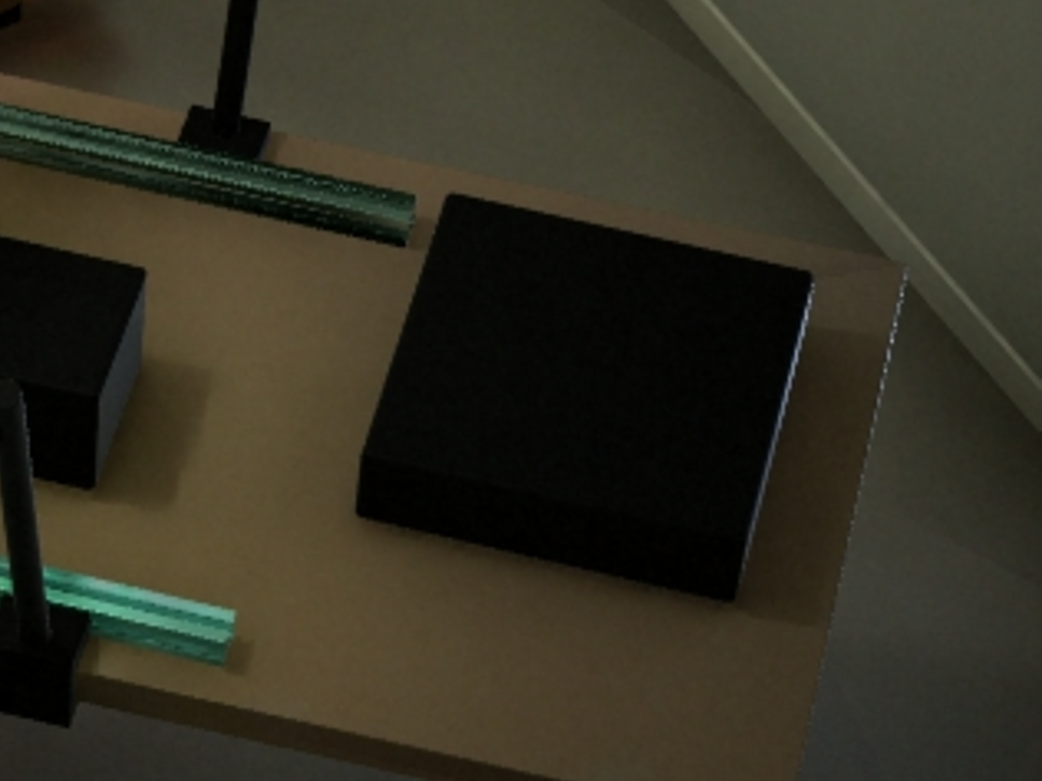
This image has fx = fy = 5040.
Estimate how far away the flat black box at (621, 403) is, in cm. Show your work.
Physical size ≈ 35.1 cm
Edges: (396, 351), (777, 439)
Size in the image = √((777 - 396)² + (439 - 351)²) = 391 px
Distance from the camera = focal length × physical size / size in the image = 5040 × 35.1 / 391 = 452.4 cm
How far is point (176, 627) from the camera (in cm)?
438.1
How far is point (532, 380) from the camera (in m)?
4.528
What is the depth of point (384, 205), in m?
4.757
